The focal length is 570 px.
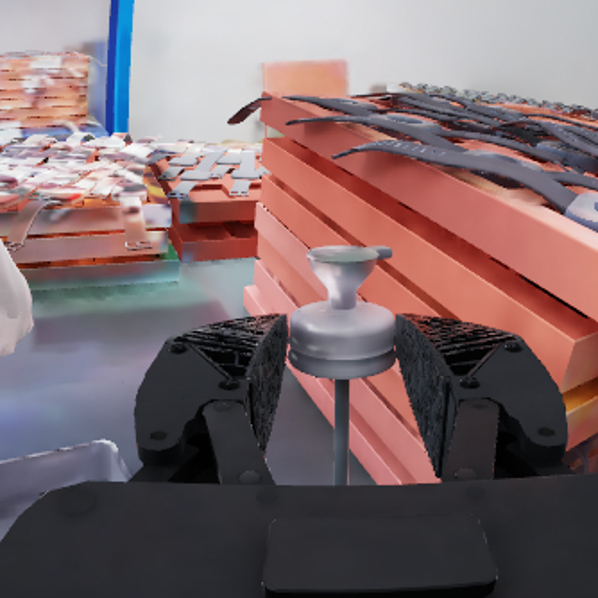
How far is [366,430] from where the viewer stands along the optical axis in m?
0.371

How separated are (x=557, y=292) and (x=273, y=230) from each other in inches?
11.92

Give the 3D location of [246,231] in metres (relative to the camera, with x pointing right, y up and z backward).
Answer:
(-0.064, 0.081, -0.686)

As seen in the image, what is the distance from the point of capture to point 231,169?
0.798 meters

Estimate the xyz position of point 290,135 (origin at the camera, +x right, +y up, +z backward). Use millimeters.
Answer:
(-6, 115, -390)

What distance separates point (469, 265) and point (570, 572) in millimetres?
219

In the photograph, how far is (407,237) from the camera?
29.3 cm

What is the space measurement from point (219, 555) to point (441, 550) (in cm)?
2.1

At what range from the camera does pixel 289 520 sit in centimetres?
5.5

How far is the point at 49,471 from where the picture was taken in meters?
0.309

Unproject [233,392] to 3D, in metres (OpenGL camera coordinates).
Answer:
(-0.014, -0.020, -0.118)

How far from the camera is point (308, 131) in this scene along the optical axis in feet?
1.200

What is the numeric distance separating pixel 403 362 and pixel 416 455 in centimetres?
16.9

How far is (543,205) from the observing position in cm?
23.0

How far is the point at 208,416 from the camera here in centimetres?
10.8

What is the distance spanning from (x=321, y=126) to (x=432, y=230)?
108 millimetres

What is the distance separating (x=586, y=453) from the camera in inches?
10.39

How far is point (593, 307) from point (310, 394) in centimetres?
27.3
